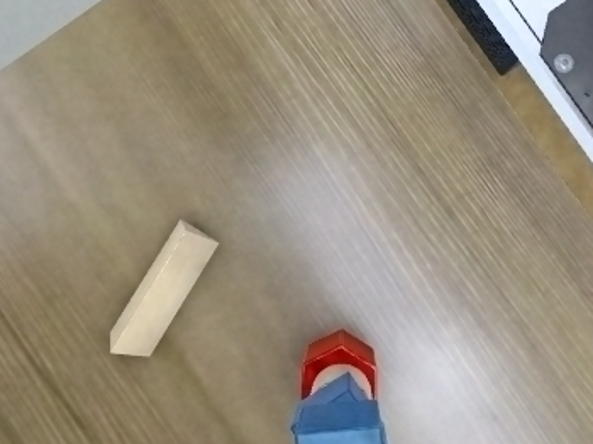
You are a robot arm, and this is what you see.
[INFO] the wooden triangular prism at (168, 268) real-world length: 7.7 cm.
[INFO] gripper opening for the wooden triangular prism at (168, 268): 2.5 cm.
